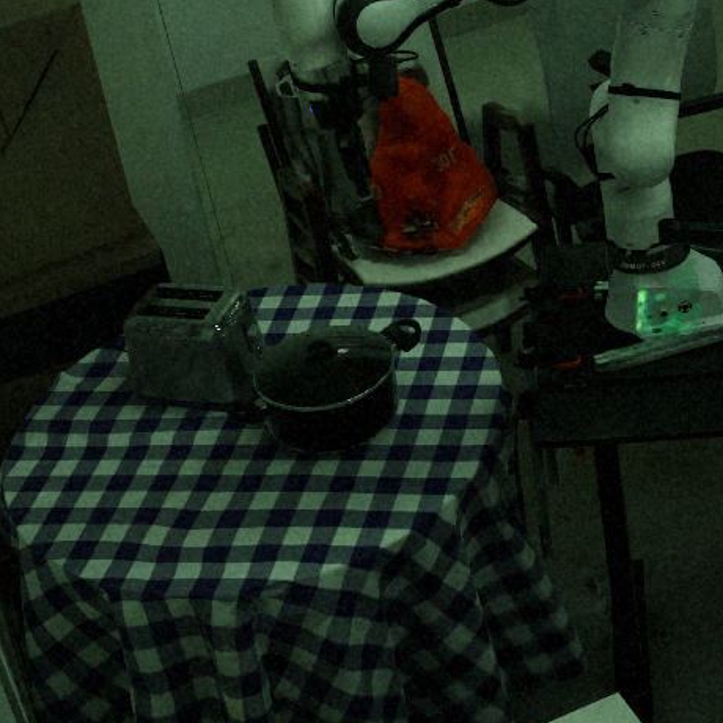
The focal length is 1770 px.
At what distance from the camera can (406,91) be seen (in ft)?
13.08

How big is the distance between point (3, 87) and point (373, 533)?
1263 millimetres

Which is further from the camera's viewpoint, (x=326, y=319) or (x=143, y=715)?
(x=326, y=319)

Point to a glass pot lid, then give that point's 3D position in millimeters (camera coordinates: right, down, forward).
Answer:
(329,373), at (-55, 20, 3015)

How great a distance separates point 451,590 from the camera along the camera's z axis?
293.0cm

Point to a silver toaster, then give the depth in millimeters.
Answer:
[186, 367], 3160 millimeters

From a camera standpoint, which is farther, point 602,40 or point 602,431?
point 602,40

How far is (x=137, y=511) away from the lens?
3.01m

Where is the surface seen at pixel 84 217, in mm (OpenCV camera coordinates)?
(-578, -300, 3698)

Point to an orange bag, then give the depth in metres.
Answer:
[420,192], 3.991 metres

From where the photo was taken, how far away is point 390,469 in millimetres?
2986

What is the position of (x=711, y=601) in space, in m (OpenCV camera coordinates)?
(0.724, 0.496, 3.662)

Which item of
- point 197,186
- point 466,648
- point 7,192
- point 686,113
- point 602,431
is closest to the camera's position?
point 602,431

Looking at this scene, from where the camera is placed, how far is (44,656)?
304.5 cm

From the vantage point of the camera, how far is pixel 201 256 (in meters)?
4.27

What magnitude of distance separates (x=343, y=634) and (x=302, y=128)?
1496mm

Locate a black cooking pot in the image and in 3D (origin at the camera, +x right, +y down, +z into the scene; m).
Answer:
[305,437], at (-0.095, 0.130, 3.018)

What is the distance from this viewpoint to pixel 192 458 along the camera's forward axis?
10.193 feet

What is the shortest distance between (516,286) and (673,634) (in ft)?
2.82

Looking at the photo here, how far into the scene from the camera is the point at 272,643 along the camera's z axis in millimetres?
2878

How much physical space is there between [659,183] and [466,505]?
25.13 inches
